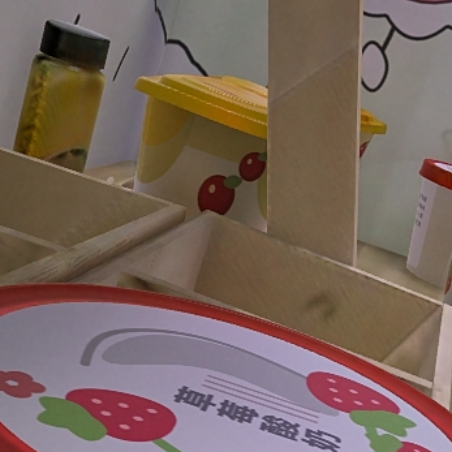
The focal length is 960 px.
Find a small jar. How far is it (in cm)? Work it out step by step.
Location: (50, 116)
Endpoints: (23, 103), (96, 121)
Span in the image = √((96 - 23)² + (121 - 103)²) = 75 px
Real span ≈ 4.4 cm
Depth = focal length · real span / span in the image = 960 · 4.4 / 75 = 56.3 cm
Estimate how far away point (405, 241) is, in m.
0.859
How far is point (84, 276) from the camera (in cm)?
32.5
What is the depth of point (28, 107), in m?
0.588
